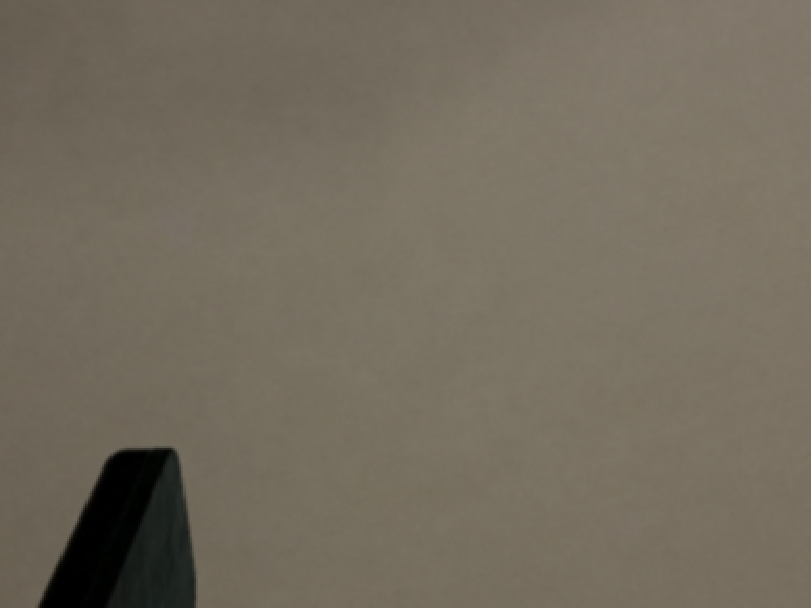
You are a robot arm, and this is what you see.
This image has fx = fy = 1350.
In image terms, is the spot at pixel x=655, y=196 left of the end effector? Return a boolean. false
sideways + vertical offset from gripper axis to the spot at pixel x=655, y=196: right: 2.0 cm, then down: 1.8 cm
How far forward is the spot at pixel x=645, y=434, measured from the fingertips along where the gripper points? 11.3 cm
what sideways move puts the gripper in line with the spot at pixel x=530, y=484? left: 0.3 cm
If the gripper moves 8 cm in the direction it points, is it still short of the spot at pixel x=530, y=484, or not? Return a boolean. true
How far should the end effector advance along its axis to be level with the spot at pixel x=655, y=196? 10.3 cm
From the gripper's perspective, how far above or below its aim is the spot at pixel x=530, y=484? down: 9.3 cm
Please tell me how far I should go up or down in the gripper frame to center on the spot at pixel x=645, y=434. down: 7.7 cm
